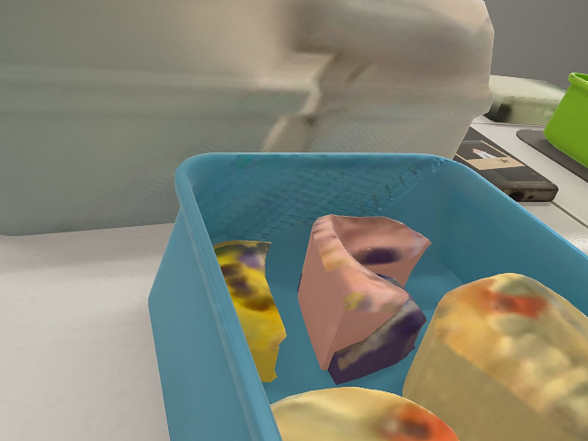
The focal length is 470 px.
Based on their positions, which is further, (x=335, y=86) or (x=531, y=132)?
(x=531, y=132)

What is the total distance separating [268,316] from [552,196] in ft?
0.91

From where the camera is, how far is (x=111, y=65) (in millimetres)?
182

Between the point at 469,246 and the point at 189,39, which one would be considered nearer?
the point at 189,39

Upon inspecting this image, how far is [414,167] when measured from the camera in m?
0.21

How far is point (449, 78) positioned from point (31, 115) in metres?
0.20

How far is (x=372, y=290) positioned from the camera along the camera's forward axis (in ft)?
0.50

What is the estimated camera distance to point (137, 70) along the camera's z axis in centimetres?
18.6

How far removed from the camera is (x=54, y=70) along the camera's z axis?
17.4cm

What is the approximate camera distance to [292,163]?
187mm

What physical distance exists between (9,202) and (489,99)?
24.9 cm

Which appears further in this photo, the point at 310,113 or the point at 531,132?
the point at 531,132

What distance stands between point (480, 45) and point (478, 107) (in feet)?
0.11

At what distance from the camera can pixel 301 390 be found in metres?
0.16

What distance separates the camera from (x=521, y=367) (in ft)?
0.43

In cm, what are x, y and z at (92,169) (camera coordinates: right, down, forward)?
(-8.7, -2.2, 20.5)

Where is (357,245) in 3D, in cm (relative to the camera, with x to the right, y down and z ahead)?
(2.6, 1.0, 19.5)

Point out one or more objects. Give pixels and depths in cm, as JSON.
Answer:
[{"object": "pink cast", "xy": [380, 314], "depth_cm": 15.7}, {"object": "dark grey mat", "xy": [570, 164], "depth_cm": 42.4}]
